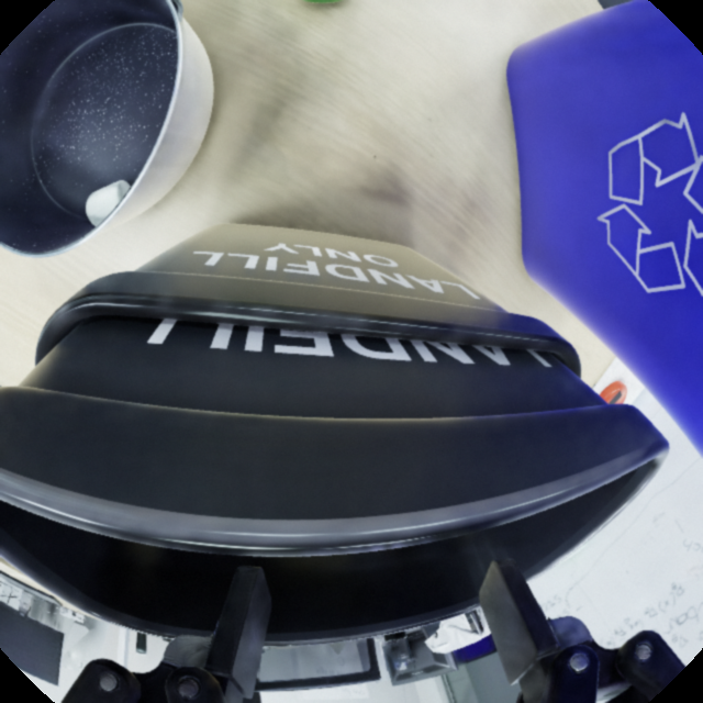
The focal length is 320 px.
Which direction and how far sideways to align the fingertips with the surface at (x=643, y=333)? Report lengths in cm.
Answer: 15.9 centimeters to the right
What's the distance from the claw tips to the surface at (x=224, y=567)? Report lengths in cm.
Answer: 7.4 centimeters
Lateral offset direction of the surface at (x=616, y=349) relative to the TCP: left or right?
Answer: Right
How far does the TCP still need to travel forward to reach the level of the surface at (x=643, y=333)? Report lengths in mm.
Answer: 58 millimeters
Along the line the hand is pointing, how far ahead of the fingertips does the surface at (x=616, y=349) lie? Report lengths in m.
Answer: 0.087 meters
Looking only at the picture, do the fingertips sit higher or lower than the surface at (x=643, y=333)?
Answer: Lower
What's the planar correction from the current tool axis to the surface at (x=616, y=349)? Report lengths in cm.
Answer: 16.8 centimeters to the right, then 5.6 centimeters up
